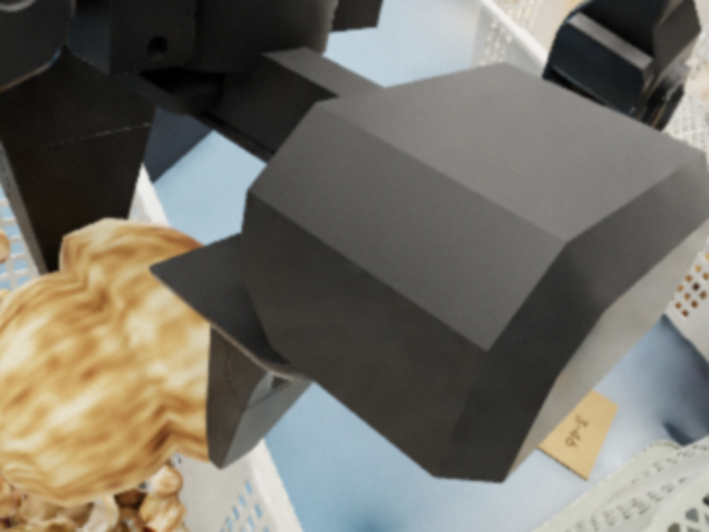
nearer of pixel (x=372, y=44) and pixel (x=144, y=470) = pixel (x=144, y=470)
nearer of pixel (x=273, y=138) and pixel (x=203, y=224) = pixel (x=273, y=138)
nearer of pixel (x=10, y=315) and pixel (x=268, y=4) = pixel (x=268, y=4)
